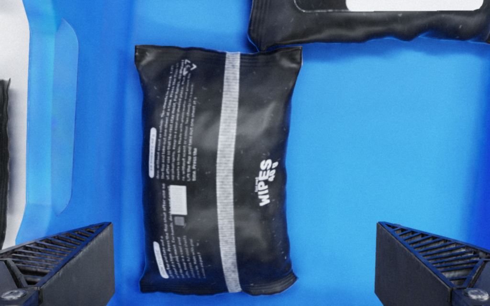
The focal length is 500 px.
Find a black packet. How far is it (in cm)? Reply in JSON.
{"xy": [225, 214], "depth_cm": 23.4}
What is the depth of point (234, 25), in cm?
25.7
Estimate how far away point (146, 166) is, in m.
0.235
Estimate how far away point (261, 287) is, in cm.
26.6
